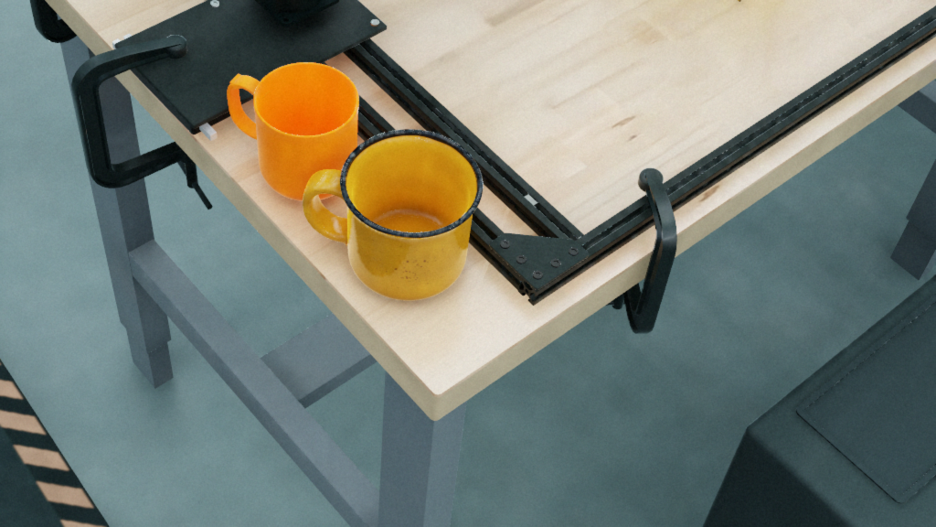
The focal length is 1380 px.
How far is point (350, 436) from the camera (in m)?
1.994
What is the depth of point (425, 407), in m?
1.095
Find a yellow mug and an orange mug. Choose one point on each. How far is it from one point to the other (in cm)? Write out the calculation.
Yellow mug: at (422, 198), depth ≈ 115.7 cm
Orange mug: at (324, 127), depth ≈ 120.6 cm
Gap in the image plane ≈ 10.9 cm
Depth gap = 120.6 - 115.7 = 4.9 cm
Straight-line distance = √(gap in the image plane² + depth gap²) = √(10.9² + 4.9²) = 12.0 cm
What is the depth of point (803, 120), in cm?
127.2
